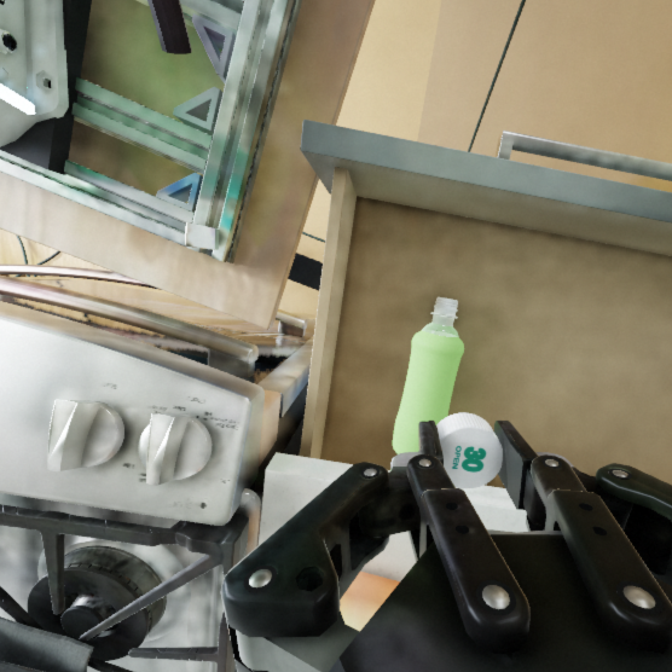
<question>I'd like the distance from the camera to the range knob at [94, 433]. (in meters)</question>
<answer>0.304 meters</answer>
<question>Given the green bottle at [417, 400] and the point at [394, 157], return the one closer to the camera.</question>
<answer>The point at [394, 157]</answer>
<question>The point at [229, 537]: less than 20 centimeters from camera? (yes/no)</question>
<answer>No</answer>
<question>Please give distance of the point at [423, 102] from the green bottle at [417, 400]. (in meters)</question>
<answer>0.993 meters</answer>
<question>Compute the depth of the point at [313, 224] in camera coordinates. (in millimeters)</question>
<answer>1173 millimeters</answer>
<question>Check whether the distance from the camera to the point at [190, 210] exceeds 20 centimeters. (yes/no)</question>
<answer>Yes</answer>
